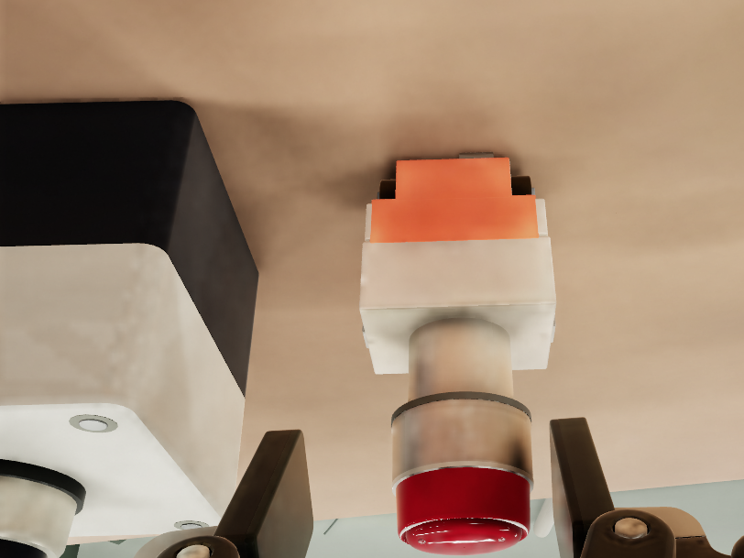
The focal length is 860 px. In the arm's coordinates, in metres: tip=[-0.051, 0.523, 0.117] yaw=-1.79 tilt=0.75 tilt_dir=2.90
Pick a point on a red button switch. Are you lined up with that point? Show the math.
Red button switch: at (454, 286)
Spot straight below the gripper: (434, 346)
Error right in the picture ≈ 0.006 m
Error up in the picture ≈ 0.017 m
Picture right, in the arm's axes = (cos(yaw), sin(yaw)) = (cos(-1.79), sin(-1.79)) = (-0.217, -0.976)
Picture up, in the arm's axes = (-sin(yaw), cos(yaw)) = (0.976, -0.217)
Move = error right × picture right + error up × picture up = 0.006 × (-0.217, -0.976) + 0.017 × (0.976, -0.217) = (0.015, -0.010) m
Target = tip + move = (-0.051, 0.523) + (0.015, -0.010) = (-0.036, 0.513) m
Length of the move = √(0.015² + (-0.010)²) = 0.018 m
Lined up (within 0.02 m)? 0.018 < 0.02, so yes
